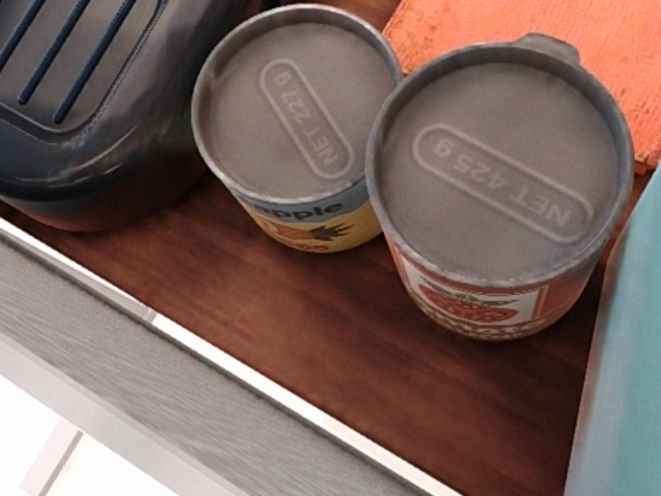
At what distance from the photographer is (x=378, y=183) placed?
22.7cm

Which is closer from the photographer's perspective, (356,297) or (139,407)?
(139,407)

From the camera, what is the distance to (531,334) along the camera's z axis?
0.927 feet

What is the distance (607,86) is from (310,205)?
114 mm

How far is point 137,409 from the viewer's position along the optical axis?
0.325ft

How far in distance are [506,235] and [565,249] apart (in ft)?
0.048

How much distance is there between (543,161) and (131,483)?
90.2 centimetres

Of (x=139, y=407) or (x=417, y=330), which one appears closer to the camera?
(x=139, y=407)

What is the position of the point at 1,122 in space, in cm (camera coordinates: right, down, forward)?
(-11.0, -4.2, 28.6)

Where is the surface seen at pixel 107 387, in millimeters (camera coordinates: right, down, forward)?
(-27, 17, 103)

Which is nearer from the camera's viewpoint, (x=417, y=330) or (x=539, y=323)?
(x=539, y=323)

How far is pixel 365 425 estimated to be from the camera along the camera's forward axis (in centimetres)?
28.6

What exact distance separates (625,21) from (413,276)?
0.426ft

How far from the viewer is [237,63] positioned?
27.3 cm

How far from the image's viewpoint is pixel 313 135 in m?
0.262

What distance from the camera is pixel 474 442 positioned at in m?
0.279

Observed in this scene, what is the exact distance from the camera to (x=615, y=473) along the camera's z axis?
15.5 centimetres
